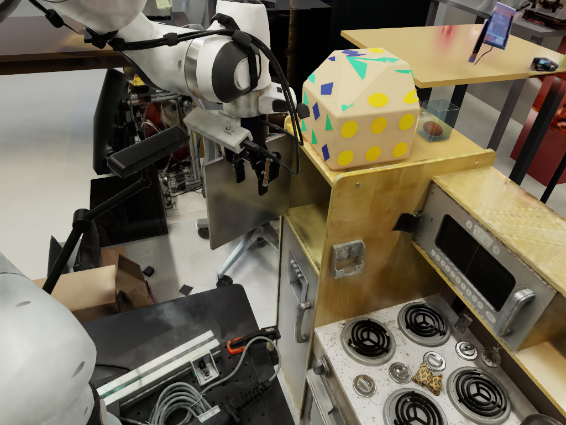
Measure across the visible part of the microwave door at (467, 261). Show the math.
True size ~ 30.4 cm
Endpoints: (421, 220), (537, 323)
Size in pixels = sqrt((537 - 421)**2 + (323 - 220)**2) = 155 px
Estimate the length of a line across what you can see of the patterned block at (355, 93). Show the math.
True size ~ 23.5 cm
Endpoints: (349, 49), (367, 164)
Size in pixels = sqrt((367 - 349)**2 + (164 - 49)**2) = 116 px
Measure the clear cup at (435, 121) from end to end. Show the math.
True size ~ 10.9 cm
Endpoints: (428, 142), (443, 98)
Size in pixels = sqrt((443 - 428)**2 + (142 - 98)**2) = 46 px
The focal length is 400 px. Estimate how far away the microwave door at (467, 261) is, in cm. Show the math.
Depth = focal length * true size / size in pixels = 400 * 30.4 / 155 = 78.5 cm
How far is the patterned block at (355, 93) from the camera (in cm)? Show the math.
Depth = focal length * true size / size in pixels = 400 * 23.5 / 116 = 81.0 cm
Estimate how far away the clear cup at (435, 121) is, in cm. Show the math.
Depth = focal length * true size / size in pixels = 400 * 10.9 / 46 = 94.8 cm
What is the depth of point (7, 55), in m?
2.02
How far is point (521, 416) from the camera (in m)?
0.88
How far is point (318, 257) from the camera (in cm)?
97.4
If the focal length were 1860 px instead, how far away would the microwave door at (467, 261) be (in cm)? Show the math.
Depth = focal length * true size / size in pixels = 1860 * 30.4 / 155 = 364.8 cm
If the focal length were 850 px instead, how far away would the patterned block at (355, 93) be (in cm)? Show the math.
Depth = focal length * true size / size in pixels = 850 * 23.5 / 116 = 172.2 cm
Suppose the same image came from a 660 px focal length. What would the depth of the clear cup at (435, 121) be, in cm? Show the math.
Depth = focal length * true size / size in pixels = 660 * 10.9 / 46 = 156.4 cm
